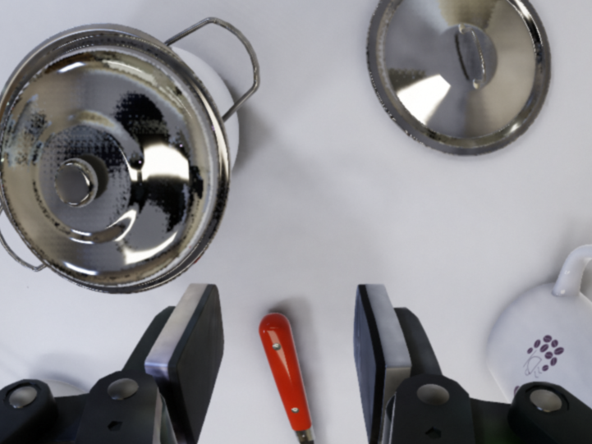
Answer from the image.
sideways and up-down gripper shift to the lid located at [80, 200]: 6 centimeters to the left / 3 centimeters up
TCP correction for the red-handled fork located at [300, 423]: 0 centimeters to the right / 14 centimeters down
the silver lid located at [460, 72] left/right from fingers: 8 centimeters to the right
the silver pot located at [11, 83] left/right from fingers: 10 centimeters to the left
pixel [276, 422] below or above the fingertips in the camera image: below
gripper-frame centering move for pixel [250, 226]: 2 centimeters to the left / 1 centimeter down
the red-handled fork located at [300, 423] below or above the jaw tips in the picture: below
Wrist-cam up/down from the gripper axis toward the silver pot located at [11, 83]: up
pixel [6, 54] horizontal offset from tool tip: 16 centimeters to the left
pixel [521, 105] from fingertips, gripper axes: 12 centimeters to the right / 6 centimeters up / 11 centimeters forward
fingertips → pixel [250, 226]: 11 centimeters
